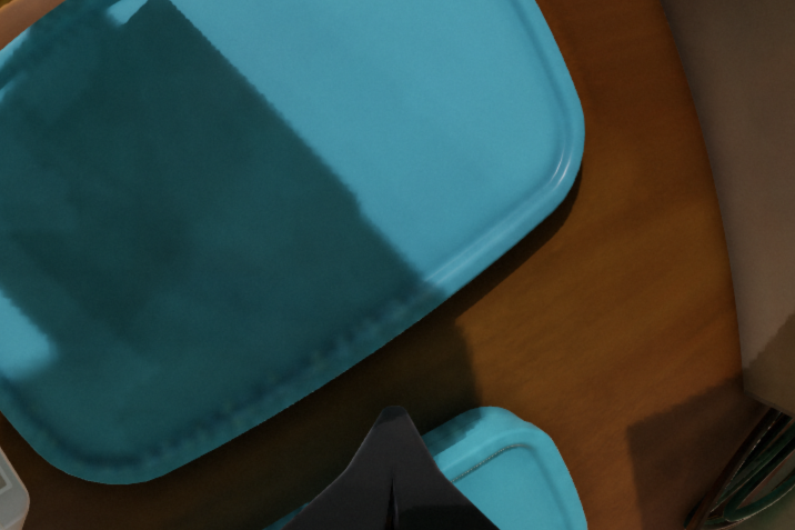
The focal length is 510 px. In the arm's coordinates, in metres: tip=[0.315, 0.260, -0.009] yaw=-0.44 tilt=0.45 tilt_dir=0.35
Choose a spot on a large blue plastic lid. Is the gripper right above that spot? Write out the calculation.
Large blue plastic lid: pixel (267, 218)
Spot straight below the gripper: (360, 385)
Gap right in the picture ≈ -0.026 m
Gap up in the picture ≈ 0.046 m
Picture right, in the arm's axes = (cos(yaw), sin(yaw)) = (cos(-0.44), sin(-0.44)) = (0.905, -0.426)
Picture up, in the arm's axes = (-sin(yaw), cos(yaw)) = (0.426, 0.905)
Move = gap right · picture right + gap up · picture up = -0.026 · (0.905, -0.426) + 0.046 · (0.426, 0.905) = (-0.004, 0.053) m
Goal = tip + move = (0.315, 0.260) + (-0.004, 0.053) = (0.311, 0.313) m
Distance to move = √((-0.004)² + 0.053²) = 0.053 m
Lined up (within 0.02 m)? 0.053 ≥ 0.02, so no
